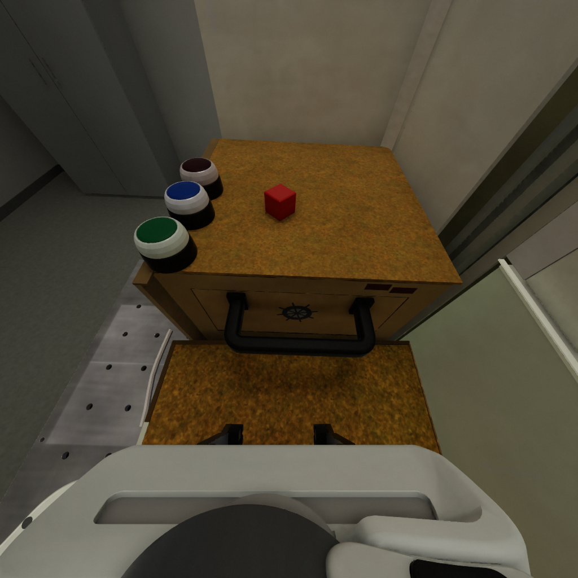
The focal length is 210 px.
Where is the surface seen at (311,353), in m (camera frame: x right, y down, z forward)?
(0.030, 0.086, 0.278)

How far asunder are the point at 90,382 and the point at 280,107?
0.83 m

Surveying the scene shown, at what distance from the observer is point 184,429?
1.113 feet

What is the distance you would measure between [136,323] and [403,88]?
2.968 ft

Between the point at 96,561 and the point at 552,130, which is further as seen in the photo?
the point at 552,130

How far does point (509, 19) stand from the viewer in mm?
227

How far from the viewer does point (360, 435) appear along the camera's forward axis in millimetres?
342

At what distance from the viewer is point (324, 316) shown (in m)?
0.37

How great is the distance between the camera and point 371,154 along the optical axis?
1.552ft

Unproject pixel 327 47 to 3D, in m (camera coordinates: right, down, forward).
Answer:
(0.069, -0.434, 0.371)

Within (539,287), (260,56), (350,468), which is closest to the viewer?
(350,468)

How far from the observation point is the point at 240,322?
30.1cm

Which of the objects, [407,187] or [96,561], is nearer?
[96,561]

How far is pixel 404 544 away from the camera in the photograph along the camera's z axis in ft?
0.21

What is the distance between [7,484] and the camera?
3.388ft

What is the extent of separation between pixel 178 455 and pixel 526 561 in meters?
0.15

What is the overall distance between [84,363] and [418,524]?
0.81m
